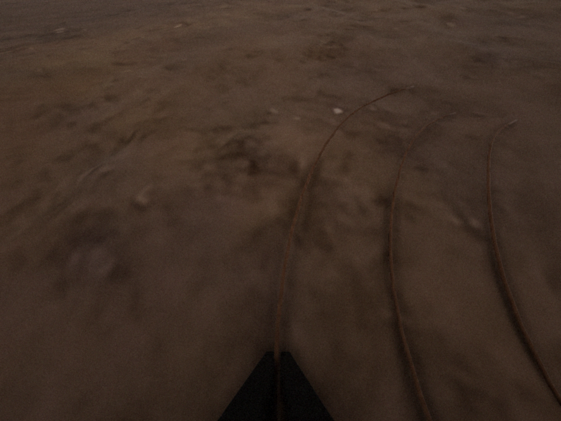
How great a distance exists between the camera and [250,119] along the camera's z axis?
23.0cm

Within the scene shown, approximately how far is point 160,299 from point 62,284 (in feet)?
0.214

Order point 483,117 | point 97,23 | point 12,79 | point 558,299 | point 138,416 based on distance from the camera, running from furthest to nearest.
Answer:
point 97,23 → point 12,79 → point 483,117 → point 558,299 → point 138,416

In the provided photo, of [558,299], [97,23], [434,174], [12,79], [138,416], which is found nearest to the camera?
[138,416]

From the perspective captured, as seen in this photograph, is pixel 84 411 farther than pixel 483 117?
No

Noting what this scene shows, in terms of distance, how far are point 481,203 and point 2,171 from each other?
450mm

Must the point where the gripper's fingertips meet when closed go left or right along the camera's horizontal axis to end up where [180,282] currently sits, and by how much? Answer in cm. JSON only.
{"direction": "left", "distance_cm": 5.9}

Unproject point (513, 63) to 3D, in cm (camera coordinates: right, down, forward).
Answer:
(37.9, -23.9, 29.6)

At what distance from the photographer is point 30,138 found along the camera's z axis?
21.8cm

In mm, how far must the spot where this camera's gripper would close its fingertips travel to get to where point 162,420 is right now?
55

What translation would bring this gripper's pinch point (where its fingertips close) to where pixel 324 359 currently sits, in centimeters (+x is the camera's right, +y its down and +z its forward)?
(2.3, 0.7, 1.1)

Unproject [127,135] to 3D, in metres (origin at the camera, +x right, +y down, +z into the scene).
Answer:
(-0.177, -0.087, 0.212)

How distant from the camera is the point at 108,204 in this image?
0.142m

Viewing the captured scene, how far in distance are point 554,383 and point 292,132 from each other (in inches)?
9.23

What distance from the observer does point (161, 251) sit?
12.0 centimetres

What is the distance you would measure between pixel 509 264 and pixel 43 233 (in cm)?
31.1

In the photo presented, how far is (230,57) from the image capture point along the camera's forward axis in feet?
1.089

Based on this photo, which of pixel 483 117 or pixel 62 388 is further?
pixel 483 117

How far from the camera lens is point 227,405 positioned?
8.2cm

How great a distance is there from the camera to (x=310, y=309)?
4.11 inches

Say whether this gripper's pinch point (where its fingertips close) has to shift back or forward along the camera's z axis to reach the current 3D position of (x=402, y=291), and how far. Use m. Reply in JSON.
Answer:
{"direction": "forward", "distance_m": 0.028}

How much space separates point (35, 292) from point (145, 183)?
0.297 feet

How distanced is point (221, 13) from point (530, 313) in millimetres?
820

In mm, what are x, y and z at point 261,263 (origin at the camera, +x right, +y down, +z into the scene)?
(-13, 35, 120)

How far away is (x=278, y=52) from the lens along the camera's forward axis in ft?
1.084

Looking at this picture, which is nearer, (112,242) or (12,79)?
(112,242)

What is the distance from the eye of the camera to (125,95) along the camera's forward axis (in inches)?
10.22
